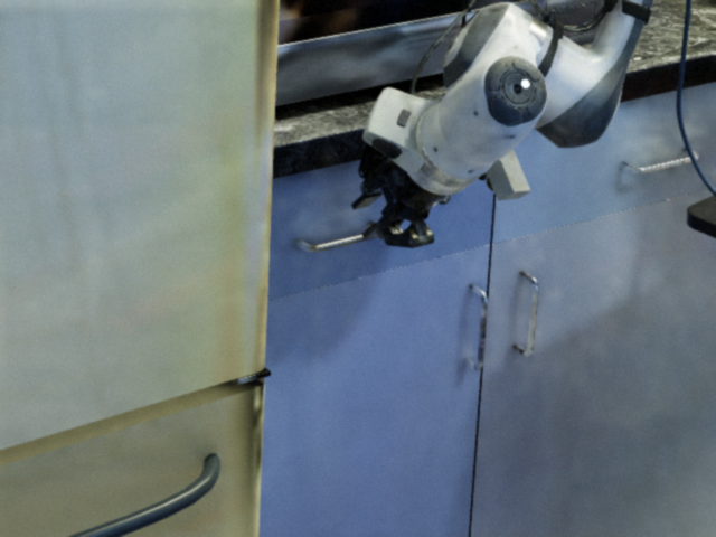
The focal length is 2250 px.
measured depth of the spot at (412,251): 2.66 m.
shallower of the spot at (420,213) and the spot at (624,159): The spot at (420,213).
the spot at (402,371) z-depth: 2.73 m.
dist the spot at (402,371) to the spot at (420,213): 0.36 m.
the spot at (521,455) camera distance: 2.91 m.
measured depth of the spot at (401,405): 2.75 m.
the spot at (278,396) camera range: 2.62 m.
